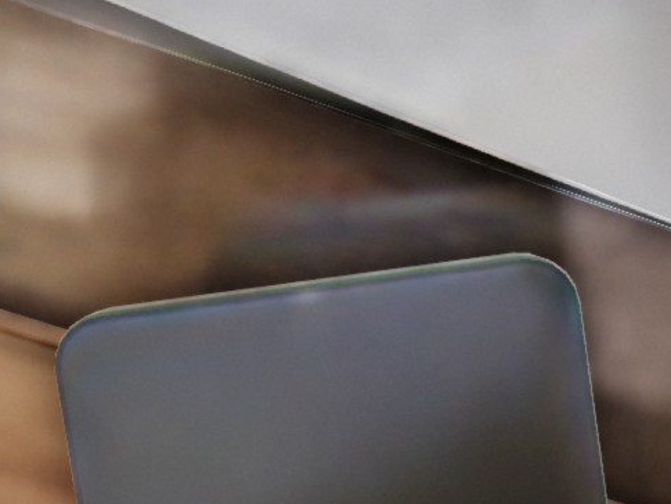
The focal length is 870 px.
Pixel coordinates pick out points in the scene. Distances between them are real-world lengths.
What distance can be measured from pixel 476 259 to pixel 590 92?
31 millimetres

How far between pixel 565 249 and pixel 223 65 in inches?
2.55

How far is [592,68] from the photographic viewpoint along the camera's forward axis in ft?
0.429

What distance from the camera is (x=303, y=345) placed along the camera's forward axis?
0.127m

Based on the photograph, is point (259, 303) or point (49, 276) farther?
point (49, 276)

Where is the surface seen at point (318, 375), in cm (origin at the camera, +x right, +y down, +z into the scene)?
(-0.2, 1.8, 12.7)

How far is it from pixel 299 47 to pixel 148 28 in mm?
26

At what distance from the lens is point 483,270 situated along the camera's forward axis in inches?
4.94

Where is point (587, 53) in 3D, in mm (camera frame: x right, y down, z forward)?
(38, -30, 131)

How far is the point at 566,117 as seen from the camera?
13.1 cm

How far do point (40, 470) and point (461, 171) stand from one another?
0.083m

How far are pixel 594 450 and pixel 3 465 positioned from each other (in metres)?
0.091

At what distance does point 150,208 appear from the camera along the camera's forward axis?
5.80 inches

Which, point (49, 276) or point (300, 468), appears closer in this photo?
point (300, 468)

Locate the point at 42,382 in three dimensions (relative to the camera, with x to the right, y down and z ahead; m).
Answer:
(-0.045, 0.020, 0.138)

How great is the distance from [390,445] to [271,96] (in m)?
0.060

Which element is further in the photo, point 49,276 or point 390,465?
point 49,276

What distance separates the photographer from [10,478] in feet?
0.455

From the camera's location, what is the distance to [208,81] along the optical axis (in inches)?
5.74

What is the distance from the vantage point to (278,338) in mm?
127

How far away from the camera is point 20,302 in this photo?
0.489ft
